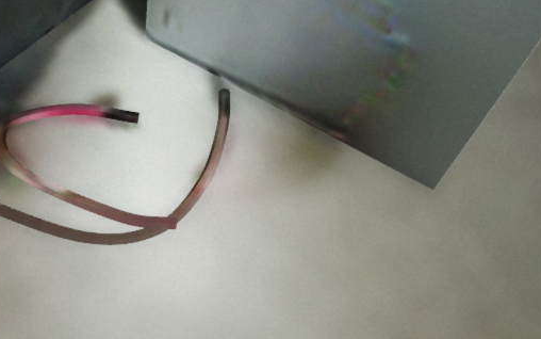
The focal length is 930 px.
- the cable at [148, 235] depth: 26.2 in.
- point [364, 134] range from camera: 27.9 in.
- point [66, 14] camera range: 29.1 in.
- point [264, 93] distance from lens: 28.6 in.
